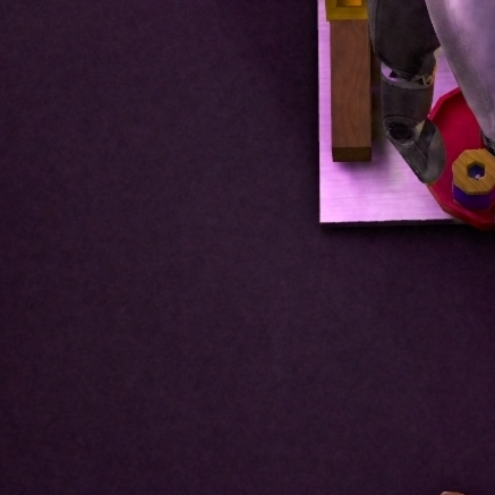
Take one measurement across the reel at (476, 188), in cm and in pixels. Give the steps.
Physical size ~ 2.9 cm
Endpoints: (476, 149), (476, 211)
Size in the image = 211 - 149 = 62 px
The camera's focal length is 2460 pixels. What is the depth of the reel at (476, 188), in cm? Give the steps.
Depth = focal length * physical size / size in the image = 2460 * 2.9 / 62 = 115.1 cm
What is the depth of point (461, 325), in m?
1.099
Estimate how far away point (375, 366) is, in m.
1.093
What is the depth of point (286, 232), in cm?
112.0
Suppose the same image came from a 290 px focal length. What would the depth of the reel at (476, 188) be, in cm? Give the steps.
Depth = focal length * physical size / size in the image = 290 * 2.9 / 62 = 13.6 cm
